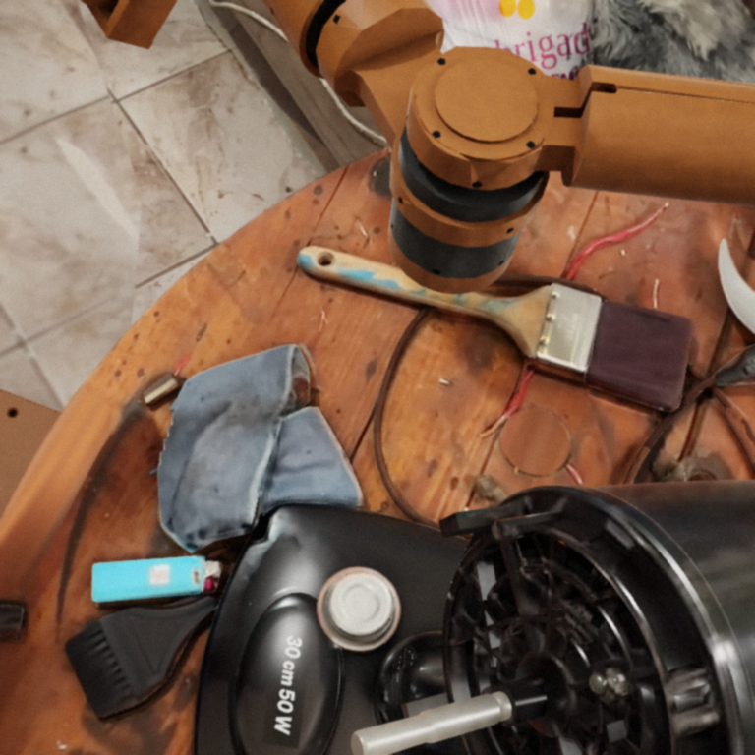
Width across the grey cap, please. About 49 mm.
will need to grip the light blue lighter, how wide is it About 23 mm.
Okay, the grey cap versus the silver fan blade: which one's closer to the camera? The grey cap.
The brown power cord near (725, 376) — depth? About 654 mm.
Any idea how wide the blue cloth near (212, 472) is? About 112 mm.
What size is the light blue lighter along its longest edge? About 75 mm.
Compare the wooden paint brush near (639, 347) with the blue cloth near (212, 472): which one is closer to the camera? The blue cloth.
Estimate the distance between the camera and the black small brush near (119, 681). About 528 mm.
